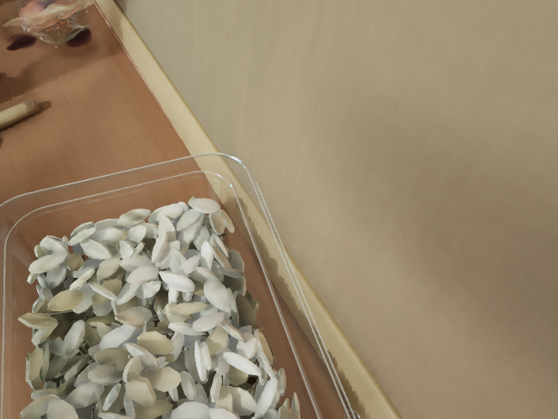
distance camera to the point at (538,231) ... 104 mm
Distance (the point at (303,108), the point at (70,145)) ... 233 mm
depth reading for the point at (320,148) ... 171 mm
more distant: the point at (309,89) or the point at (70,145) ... The point at (70,145)
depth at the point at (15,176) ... 309 mm
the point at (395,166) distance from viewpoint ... 137 mm
